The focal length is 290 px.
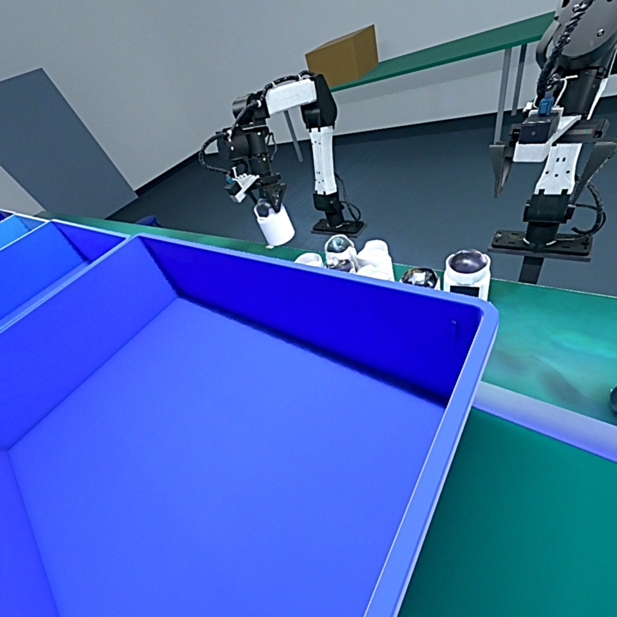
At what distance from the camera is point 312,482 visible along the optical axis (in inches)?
11.71

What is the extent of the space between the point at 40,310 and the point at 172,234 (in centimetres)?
130.9

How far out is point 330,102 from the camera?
838 millimetres

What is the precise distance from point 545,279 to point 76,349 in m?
2.000

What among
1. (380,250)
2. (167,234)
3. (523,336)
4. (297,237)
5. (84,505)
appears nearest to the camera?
(84,505)

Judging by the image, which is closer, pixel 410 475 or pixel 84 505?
pixel 410 475

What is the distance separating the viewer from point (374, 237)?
7.597 feet

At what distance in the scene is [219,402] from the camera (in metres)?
0.404

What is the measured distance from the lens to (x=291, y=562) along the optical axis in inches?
10.18

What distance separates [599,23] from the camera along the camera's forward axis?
293 millimetres

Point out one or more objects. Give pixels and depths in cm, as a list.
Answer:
- white housing [284,232]: 88.8 cm

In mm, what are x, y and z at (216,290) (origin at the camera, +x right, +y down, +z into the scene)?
(-159, -32, 500)

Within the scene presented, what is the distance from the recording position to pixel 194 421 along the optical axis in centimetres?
39.5

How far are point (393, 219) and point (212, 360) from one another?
90.16 inches

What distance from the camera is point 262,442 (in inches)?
13.54

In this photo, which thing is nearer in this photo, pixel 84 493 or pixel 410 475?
pixel 410 475

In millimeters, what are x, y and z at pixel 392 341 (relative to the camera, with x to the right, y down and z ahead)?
(87, 35, 300)

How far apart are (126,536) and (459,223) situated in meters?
2.382
